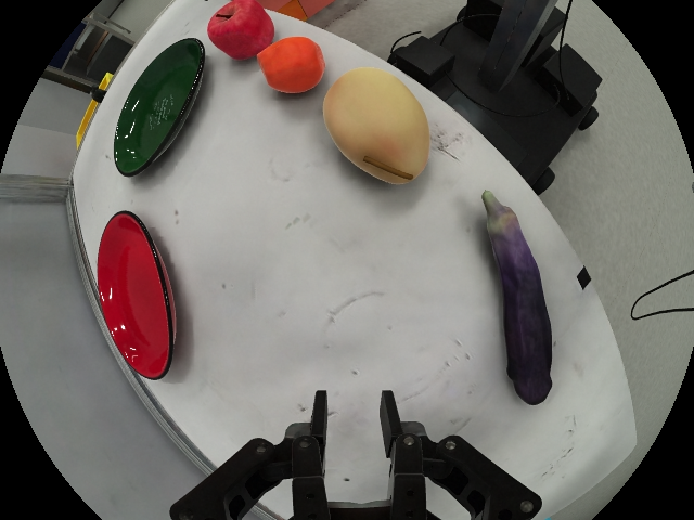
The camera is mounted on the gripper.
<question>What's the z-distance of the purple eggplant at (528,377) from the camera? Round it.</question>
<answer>about 15 centimeters</answer>
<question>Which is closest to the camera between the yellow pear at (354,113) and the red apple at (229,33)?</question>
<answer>the yellow pear</answer>
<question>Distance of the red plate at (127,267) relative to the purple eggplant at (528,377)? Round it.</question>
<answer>about 52 centimeters</answer>
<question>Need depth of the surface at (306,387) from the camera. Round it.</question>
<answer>about 22 centimeters</answer>
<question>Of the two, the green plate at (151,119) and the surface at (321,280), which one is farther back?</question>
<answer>the green plate at (151,119)</answer>
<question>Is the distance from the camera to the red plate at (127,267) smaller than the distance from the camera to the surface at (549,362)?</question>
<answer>nope</answer>
